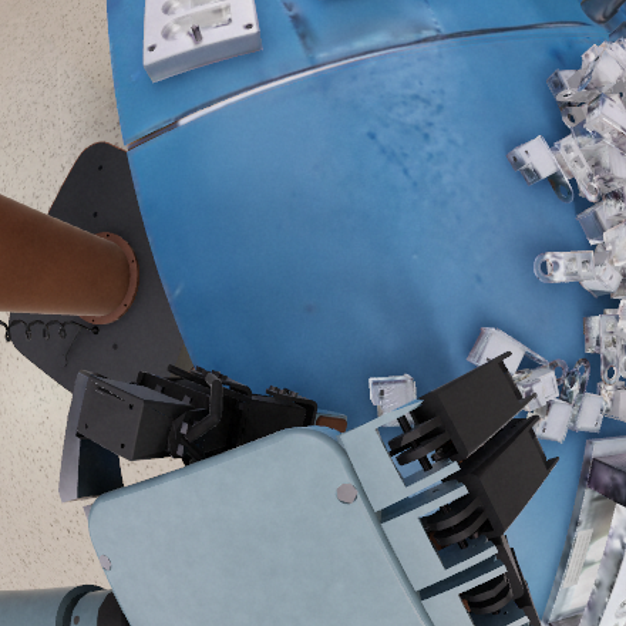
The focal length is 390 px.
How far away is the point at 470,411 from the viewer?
0.101m

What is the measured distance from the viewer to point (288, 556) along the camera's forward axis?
86mm

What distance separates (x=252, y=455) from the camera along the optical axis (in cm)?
9.4

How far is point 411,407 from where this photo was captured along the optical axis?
9.1cm

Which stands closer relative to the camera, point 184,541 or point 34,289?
point 184,541

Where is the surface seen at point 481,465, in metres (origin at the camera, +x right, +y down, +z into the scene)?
(0.045, 0.043, 0.095)

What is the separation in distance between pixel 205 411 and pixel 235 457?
3.3 centimetres

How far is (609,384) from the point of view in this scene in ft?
0.612

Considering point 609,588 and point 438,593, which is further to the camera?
point 609,588

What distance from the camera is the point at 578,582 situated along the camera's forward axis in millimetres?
193

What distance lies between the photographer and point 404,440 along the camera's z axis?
92mm

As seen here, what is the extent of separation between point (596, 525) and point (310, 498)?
0.246m

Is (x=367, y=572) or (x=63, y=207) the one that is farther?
(x=63, y=207)

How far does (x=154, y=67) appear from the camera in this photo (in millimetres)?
201

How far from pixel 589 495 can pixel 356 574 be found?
0.215m

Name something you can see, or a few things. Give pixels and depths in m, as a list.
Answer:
- white jig holder [568, 598]: 0.192 m
- whitish housing [606, 70]: 0.162 m

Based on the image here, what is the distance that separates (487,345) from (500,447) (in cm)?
9.9

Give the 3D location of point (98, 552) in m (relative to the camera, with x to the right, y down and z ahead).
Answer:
(-0.071, 0.073, 0.095)
